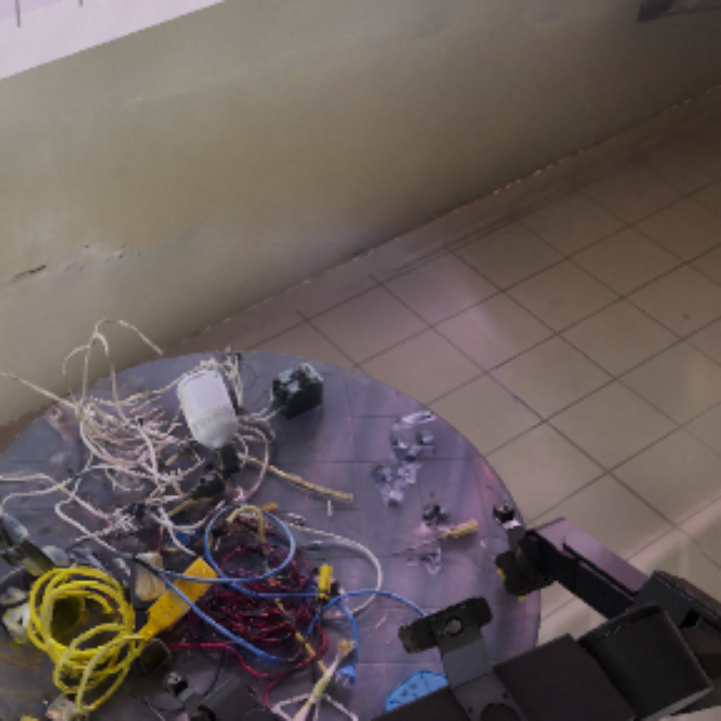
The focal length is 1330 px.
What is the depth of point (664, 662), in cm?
138.4
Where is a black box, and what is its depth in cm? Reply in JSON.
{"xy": [289, 391], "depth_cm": 236.0}
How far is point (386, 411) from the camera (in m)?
2.42
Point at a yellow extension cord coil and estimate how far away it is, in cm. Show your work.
Position in the image: (78, 662)
Edges: (51, 658), (129, 587)
Span in the image = √((129 - 51)² + (658 - 587)²) = 105 px
True span ≈ 16.0 cm
Depth = focal length × true span / span in the image = 1330 × 16.0 / 105 = 202.7 cm
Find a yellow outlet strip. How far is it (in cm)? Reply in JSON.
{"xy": [161, 612], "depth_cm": 204.0}
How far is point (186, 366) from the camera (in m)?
2.49
